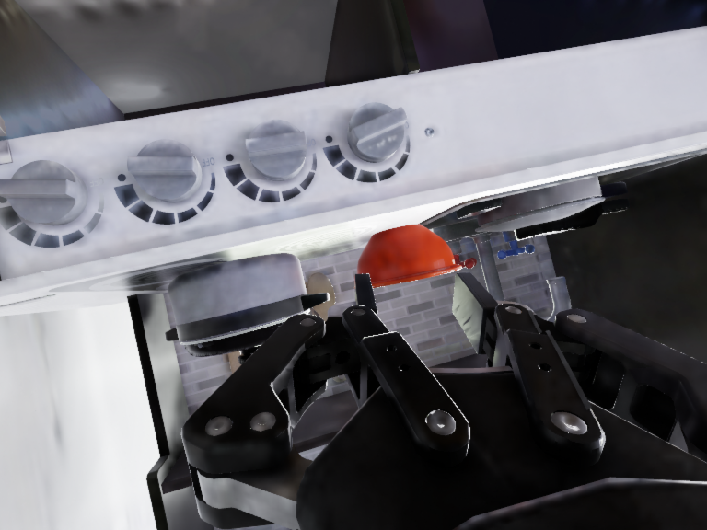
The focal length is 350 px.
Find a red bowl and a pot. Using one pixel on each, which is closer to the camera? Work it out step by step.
Red bowl: at (387, 255), depth: about 31.8 cm
Pot: at (245, 306), depth: about 27.3 cm
Compare the depths: 27.3 < 31.8
Closer to the camera: pot
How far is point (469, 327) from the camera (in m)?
0.15
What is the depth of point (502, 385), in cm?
8.8
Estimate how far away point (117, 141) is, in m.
0.23
